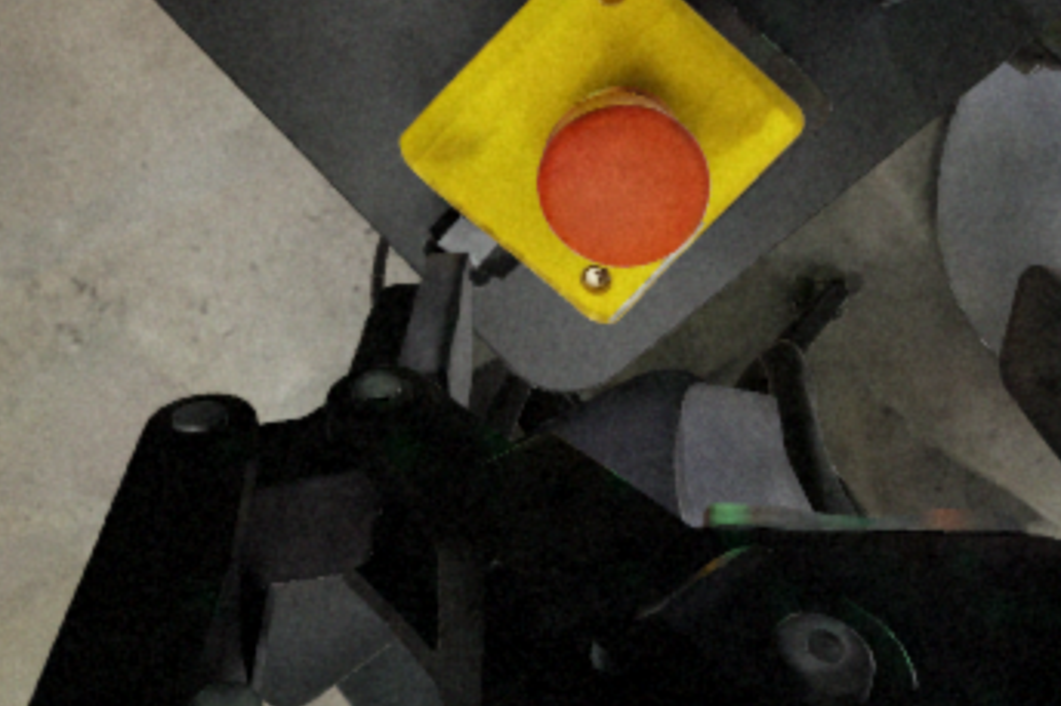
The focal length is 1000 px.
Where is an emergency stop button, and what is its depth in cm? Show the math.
Location: (649, 198)
Edge pixels: (558, 120), (684, 246)
Size in the image = sqrt((684 - 558)**2 + (246 - 120)**2) = 178 px
Physical size ~ 4.1 cm
Distance from the camera = focal length * physical size / size in the image = 1000 * 4.1 / 178 = 23.0 cm
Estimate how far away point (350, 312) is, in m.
1.175
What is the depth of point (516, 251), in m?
0.263
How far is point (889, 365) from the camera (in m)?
1.220
